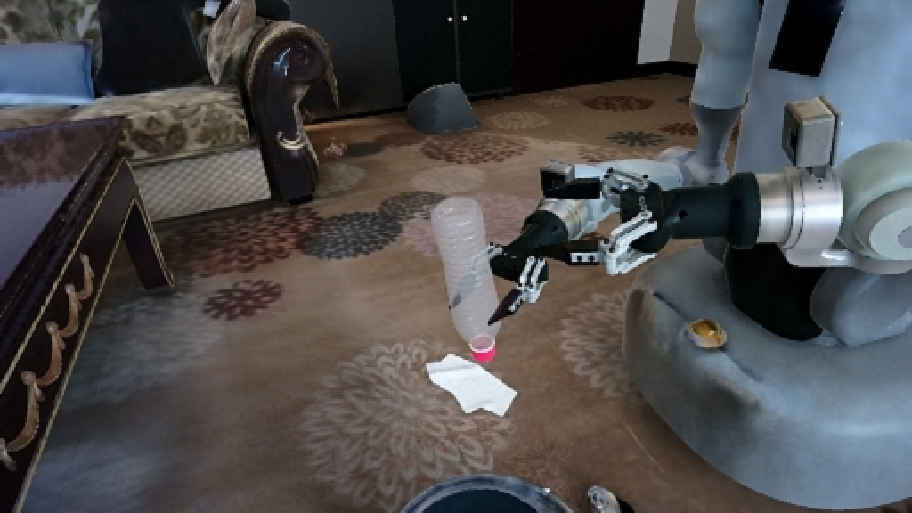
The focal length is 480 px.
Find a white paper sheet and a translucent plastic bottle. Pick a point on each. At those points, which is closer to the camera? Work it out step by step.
White paper sheet: at (455, 374), depth: about 109.2 cm
Translucent plastic bottle: at (472, 319), depth: about 56.8 cm
Depths: 56.8 < 109.2
Answer: translucent plastic bottle
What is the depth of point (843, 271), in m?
0.63
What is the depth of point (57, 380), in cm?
66.7
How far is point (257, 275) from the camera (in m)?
1.54
